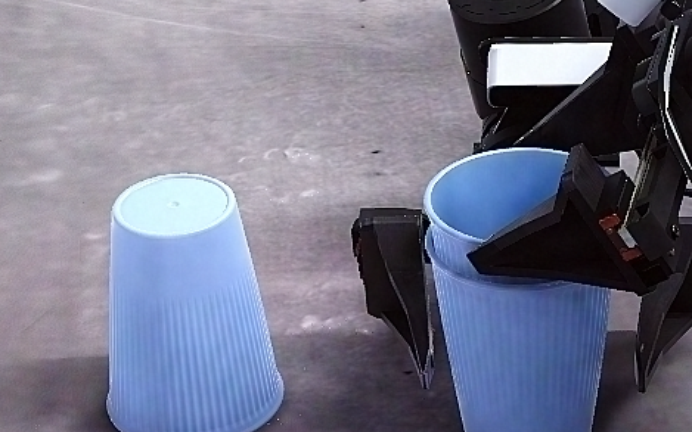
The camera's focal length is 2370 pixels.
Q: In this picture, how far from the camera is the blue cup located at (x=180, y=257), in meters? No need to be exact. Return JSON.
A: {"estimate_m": 1.0}
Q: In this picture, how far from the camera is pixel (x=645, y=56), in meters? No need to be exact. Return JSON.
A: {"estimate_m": 1.0}
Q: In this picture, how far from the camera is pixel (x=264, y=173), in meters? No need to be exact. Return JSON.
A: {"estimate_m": 1.3}
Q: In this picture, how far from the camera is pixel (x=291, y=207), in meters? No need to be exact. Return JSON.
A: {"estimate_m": 1.3}
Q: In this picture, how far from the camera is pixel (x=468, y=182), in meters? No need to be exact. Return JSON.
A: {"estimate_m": 1.0}
